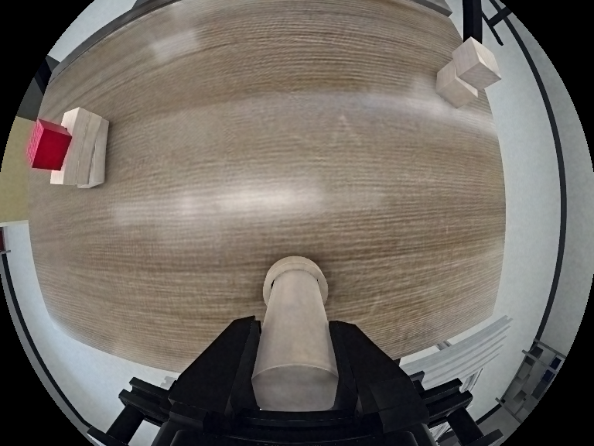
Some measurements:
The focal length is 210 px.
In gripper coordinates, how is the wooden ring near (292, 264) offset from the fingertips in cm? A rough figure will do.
0 cm to the left, 2 cm up and 5 cm forward
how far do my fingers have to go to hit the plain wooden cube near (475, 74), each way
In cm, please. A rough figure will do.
14 cm to the right, 16 cm up and 3 cm forward
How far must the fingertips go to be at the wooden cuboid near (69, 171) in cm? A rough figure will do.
About 19 cm
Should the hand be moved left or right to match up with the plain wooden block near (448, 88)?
Right
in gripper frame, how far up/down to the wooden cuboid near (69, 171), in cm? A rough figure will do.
9 cm up
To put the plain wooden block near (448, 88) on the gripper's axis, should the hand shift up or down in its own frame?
Up
